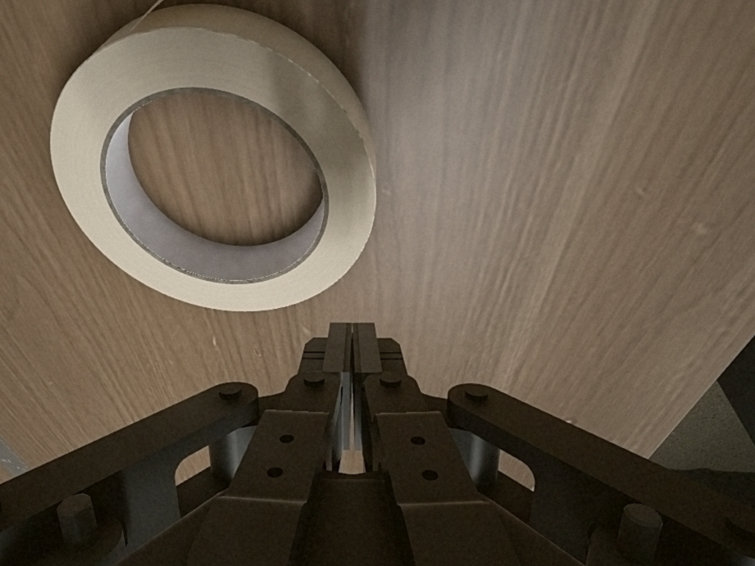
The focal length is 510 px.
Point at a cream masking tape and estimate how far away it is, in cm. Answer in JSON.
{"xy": [154, 242], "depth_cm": 21.0}
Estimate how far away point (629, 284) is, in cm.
23.5
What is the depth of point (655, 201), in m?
0.20
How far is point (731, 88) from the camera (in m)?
0.17
